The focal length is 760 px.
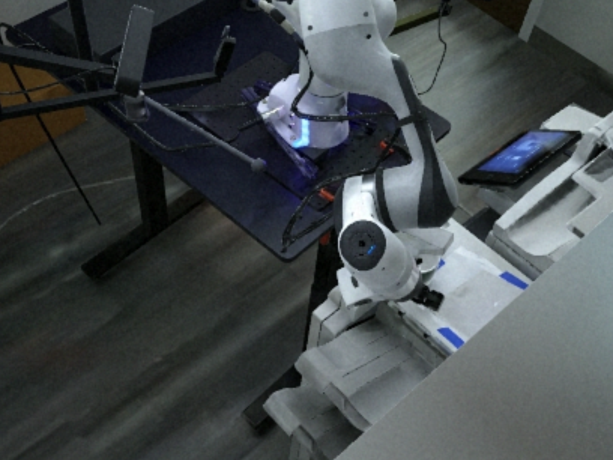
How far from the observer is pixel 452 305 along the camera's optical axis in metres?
1.615

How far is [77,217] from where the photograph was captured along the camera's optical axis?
115.57 inches

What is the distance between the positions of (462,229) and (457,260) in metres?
0.096

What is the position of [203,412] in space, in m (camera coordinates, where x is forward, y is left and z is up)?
(2.482, 0.335, -0.594)

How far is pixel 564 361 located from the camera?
615mm

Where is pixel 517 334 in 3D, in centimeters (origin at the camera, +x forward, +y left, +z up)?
(62.8, -17.5, -8.7)

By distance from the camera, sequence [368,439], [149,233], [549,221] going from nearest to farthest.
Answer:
[368,439]
[549,221]
[149,233]

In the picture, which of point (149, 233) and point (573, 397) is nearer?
point (573, 397)

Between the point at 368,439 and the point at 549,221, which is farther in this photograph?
the point at 549,221

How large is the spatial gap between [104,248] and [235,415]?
0.831 metres

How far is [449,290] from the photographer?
1.642 m

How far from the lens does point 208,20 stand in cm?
205.0

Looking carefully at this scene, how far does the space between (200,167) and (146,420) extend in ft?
3.489

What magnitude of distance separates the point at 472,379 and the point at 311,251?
2.336m

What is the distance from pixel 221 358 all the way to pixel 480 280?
1.206 metres

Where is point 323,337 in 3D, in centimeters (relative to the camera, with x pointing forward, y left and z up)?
(166.5, -3.8, -23.5)

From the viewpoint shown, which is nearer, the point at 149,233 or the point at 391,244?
the point at 391,244

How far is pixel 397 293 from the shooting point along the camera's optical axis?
1.188 metres

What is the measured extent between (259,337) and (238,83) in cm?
106.3

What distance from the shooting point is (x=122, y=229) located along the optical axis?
114.91 inches

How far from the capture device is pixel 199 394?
252.0 cm

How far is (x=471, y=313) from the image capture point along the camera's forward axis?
1.608 meters

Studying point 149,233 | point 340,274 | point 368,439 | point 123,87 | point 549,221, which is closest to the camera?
point 368,439
